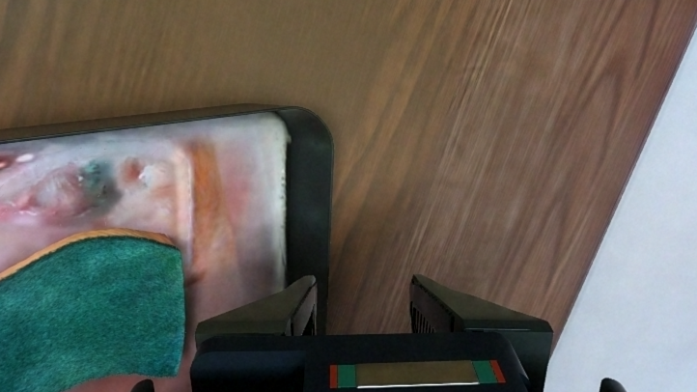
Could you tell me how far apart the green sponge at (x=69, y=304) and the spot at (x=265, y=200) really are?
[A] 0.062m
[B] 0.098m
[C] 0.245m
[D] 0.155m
B
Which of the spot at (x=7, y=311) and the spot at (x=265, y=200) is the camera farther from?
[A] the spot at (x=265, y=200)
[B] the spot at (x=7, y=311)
A
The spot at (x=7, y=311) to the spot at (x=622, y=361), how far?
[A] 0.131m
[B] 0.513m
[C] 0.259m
B
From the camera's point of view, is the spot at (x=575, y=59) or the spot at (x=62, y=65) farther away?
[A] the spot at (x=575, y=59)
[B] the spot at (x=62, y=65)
A
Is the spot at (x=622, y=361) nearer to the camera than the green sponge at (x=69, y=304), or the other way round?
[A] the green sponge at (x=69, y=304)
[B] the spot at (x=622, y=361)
A
